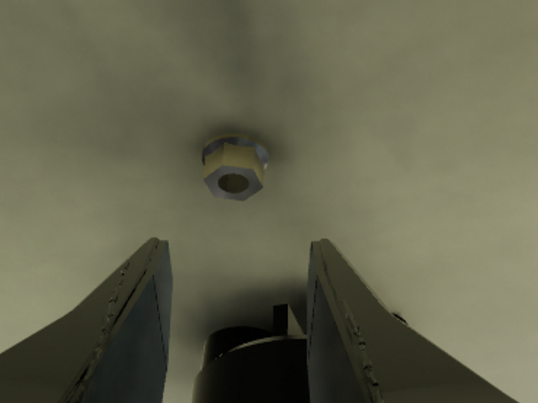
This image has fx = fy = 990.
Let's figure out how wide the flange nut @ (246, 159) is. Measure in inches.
about 0.4 inches

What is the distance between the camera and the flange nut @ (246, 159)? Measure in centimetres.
about 16.1 centimetres

